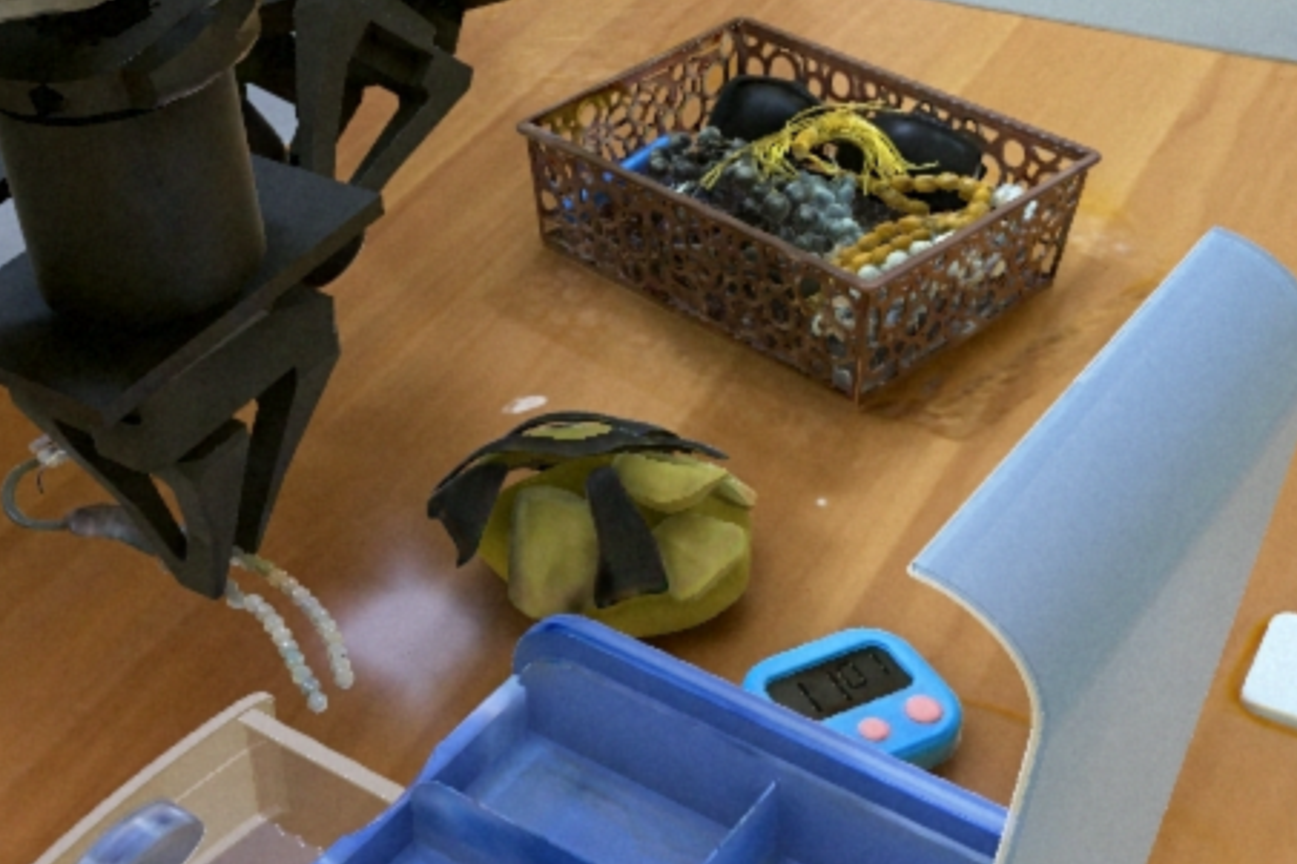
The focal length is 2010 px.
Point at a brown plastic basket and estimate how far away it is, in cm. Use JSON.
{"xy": [1066, 205], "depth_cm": 89.3}
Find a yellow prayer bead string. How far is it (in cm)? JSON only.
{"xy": [870, 242], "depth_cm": 89.4}
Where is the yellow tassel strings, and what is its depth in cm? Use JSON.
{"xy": [799, 144], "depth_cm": 95.4}
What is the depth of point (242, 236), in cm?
47.5
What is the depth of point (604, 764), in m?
0.533
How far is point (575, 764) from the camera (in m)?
0.534
